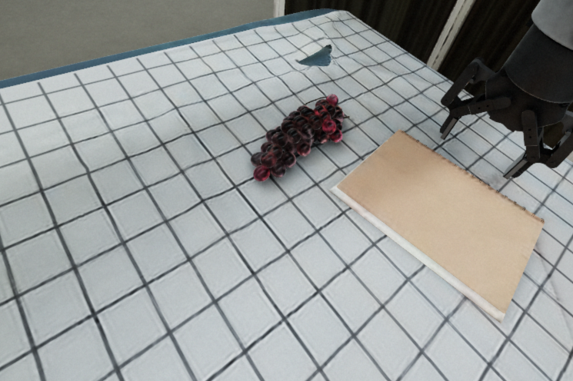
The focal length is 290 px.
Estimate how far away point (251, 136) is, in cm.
36.5
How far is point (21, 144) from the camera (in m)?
0.306
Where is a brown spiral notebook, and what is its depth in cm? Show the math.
Pixel: (502, 233)
Edge pixels: (370, 154), (522, 272)
Span in the image = √((522 − 370)² + (272 − 154)²) = 192 px
True span ≈ 20.7 cm
Depth = focal length × true span / span in the image = 290 × 20.7 / 192 = 31.3 cm
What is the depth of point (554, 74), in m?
0.259
